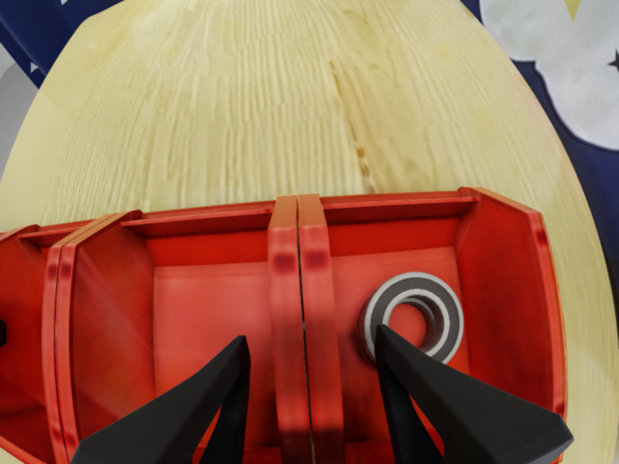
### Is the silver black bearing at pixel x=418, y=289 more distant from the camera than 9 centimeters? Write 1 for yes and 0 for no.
1

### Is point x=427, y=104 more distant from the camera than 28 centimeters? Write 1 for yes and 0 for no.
0

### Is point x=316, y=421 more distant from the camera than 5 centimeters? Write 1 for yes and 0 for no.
1

